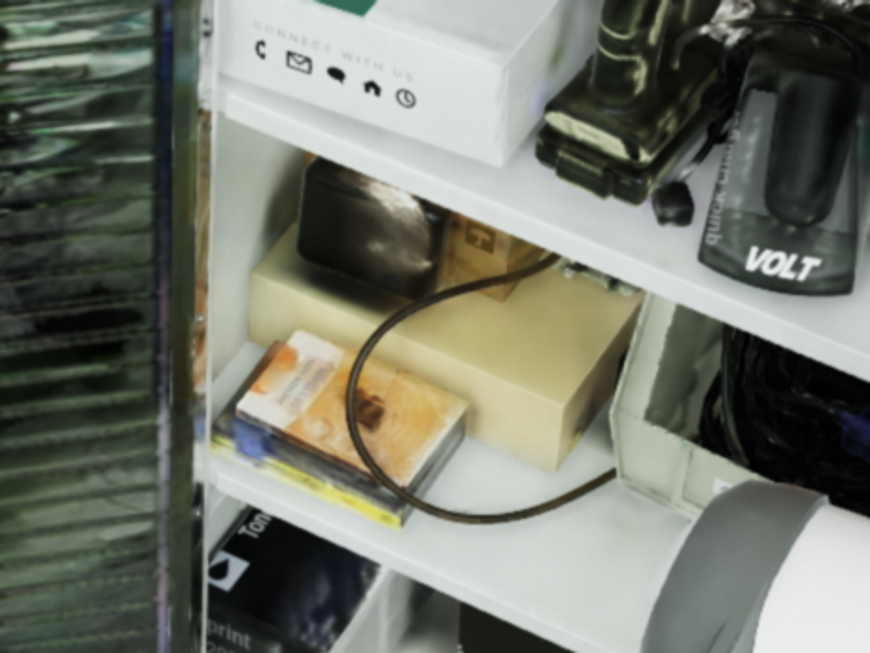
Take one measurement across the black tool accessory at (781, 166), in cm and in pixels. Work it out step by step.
Physical size: about 13.2 cm
Edge pixels: (736, 281), (822, 62)
Apparent size = sqrt((822 - 736)^2 + (281 - 62)^2) = 235 px
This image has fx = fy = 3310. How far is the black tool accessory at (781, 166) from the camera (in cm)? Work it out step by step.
Depth = focal length * physical size / apparent size = 3310 * 13.2 / 235 = 185.9 cm
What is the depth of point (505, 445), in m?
2.127
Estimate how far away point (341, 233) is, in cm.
211.7
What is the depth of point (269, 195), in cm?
213.0
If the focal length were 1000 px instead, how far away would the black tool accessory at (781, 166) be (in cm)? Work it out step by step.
Depth = focal length * physical size / apparent size = 1000 * 13.2 / 235 = 56.2 cm
